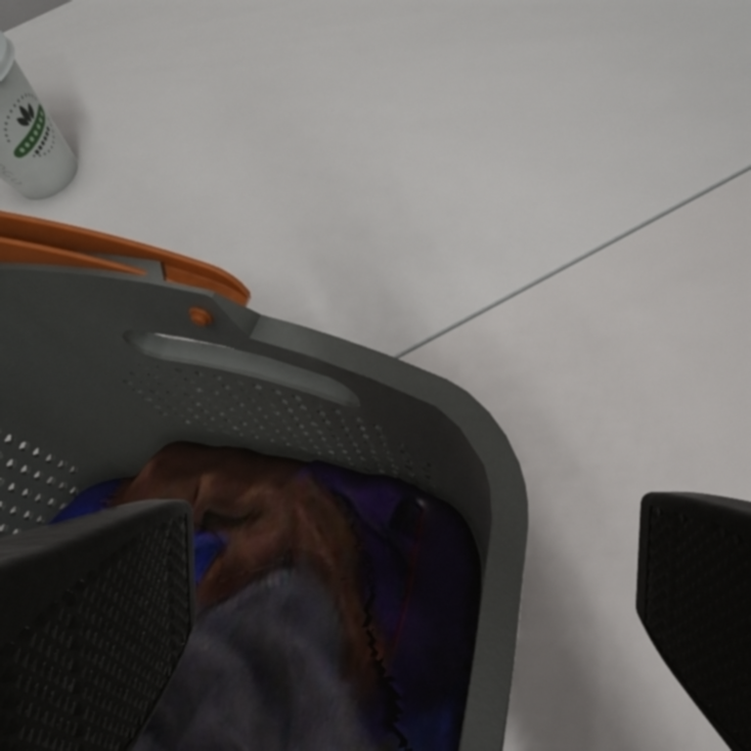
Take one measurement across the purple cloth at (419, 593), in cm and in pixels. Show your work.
Physical span: about 5.5 cm
Endpoints: (368, 611), (481, 573)
Span in the image = sqrt((481 - 368)^2 + (611 - 573)^2) = 119 px
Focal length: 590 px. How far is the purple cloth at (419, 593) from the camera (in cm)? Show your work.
Distance = focal length * physical span / span in the image = 590 * 5.5 / 119 = 27.3 cm
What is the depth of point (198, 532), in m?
0.29
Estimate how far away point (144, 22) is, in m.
0.63
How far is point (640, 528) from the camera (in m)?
0.09
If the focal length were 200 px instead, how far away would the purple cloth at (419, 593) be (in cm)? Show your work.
Distance = focal length * physical span / span in the image = 200 * 5.5 / 119 = 9.2 cm
